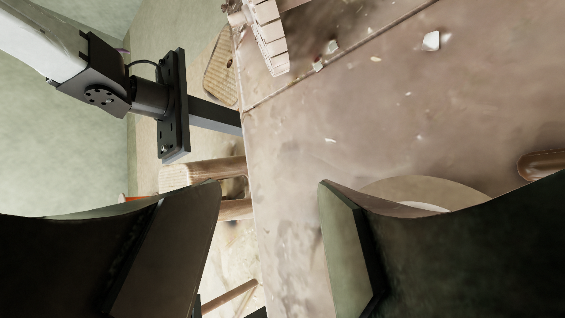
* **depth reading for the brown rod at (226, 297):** 1.152 m
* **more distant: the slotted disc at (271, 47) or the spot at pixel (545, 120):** the slotted disc at (271, 47)
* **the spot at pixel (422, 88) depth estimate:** 0.186 m
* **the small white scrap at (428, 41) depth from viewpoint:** 0.184 m
